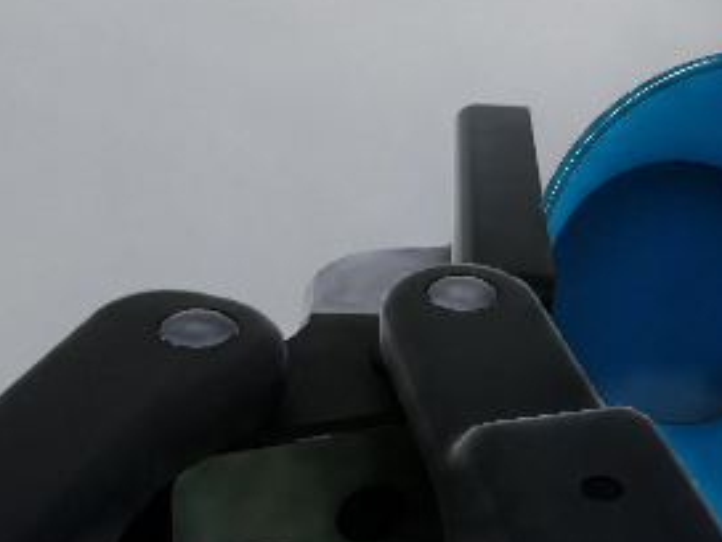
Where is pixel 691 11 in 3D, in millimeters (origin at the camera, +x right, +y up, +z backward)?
(43, 33, -226)

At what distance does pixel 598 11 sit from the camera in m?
0.227

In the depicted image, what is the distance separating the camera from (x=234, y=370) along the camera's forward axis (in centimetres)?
11.6

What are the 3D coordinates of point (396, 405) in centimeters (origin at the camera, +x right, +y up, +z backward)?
(0.2, -0.9, -12.2)

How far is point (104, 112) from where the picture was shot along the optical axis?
0.749ft

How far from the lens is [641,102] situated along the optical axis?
0.144m

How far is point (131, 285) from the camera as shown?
22.8cm

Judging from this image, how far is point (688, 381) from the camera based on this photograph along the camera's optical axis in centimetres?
19.4

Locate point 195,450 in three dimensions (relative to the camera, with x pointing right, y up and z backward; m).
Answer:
(-0.010, -0.011, -0.113)

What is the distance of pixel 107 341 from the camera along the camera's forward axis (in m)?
0.118

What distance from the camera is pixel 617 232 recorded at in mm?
194

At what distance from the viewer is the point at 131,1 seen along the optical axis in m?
0.228

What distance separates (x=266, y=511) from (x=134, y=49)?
0.389ft
